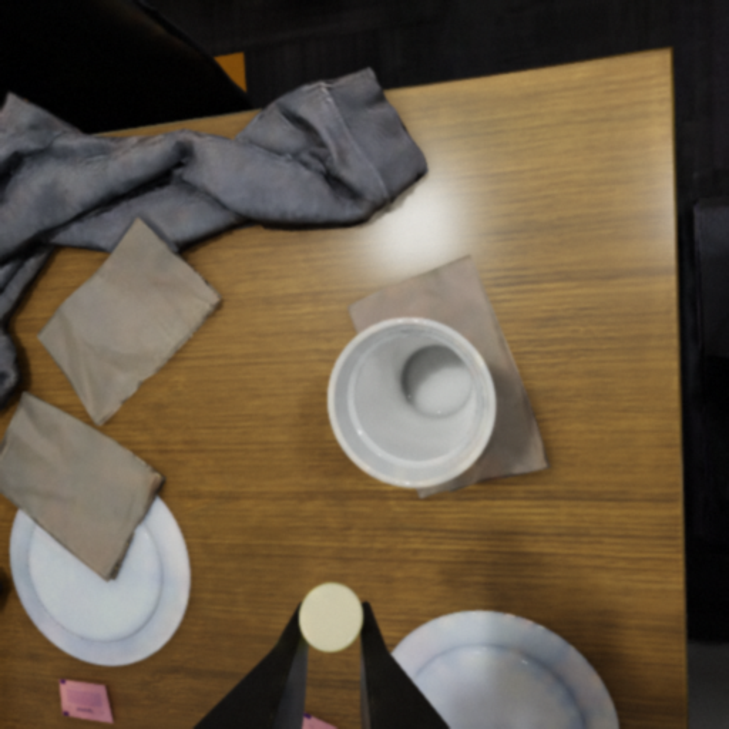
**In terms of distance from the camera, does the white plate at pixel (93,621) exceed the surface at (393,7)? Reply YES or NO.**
NO

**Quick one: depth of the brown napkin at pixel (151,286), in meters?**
0.497 meters

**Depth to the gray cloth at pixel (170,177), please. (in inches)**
19.0 inches

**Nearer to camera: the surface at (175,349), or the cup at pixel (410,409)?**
The cup at pixel (410,409)

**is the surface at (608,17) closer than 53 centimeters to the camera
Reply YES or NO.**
NO

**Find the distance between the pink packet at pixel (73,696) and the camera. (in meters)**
0.546 meters

